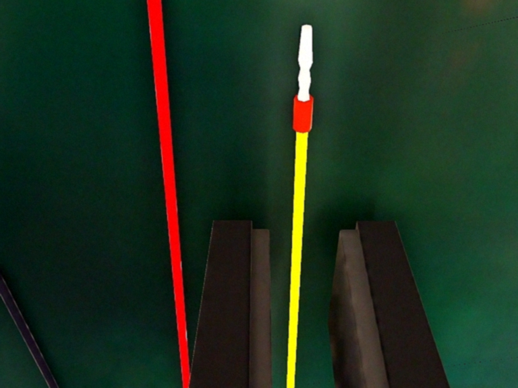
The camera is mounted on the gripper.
1. To center the gripper on the black wire seen at (8, 300), go left or right?
[A] left [B] right
[A]
2. Is the arm lined up on the point at (305, 149), give or take 45 millimeters?
[A] Yes [B] No
[A]
3. Estimate the camera's range to the red wire seen at (158, 73).
[A] 854 millimeters [B] 183 millimeters [C] 395 millimeters [D] 84 millimeters
[D]
4. What is the distance that the fingertips are from the point at (168, 145)?
[A] 35 millimeters [B] 51 millimeters [C] 24 millimeters [D] 74 millimeters
[A]
5. Should the hand be moved left or right to match up with the red wire seen at (158, 73)?
[A] right [B] left
[B]
